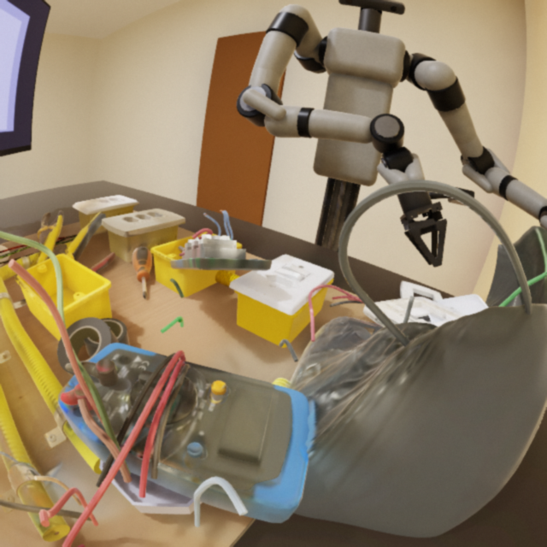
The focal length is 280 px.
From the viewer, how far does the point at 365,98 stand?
58.2 centimetres

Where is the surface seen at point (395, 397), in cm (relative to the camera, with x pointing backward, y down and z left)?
(-11.1, 5.5, -5.4)

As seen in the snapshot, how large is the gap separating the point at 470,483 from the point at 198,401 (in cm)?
15.6

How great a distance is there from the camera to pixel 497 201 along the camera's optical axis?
149.4 cm

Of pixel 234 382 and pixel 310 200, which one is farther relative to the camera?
pixel 310 200

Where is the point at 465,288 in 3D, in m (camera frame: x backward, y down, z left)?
(-1.791, 0.112, -1.436)

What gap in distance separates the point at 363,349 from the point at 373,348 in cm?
1.0

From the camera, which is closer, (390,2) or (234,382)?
(234,382)

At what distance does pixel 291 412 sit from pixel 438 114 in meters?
2.136

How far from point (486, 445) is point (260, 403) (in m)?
0.124

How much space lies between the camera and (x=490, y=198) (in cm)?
151.8

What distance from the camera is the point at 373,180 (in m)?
0.663

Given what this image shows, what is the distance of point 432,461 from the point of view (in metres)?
0.103

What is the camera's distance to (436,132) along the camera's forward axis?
5.168 ft

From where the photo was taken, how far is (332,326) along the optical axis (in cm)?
27.4

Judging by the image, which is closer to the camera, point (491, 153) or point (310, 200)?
point (491, 153)

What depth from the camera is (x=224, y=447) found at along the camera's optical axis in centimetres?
11.6
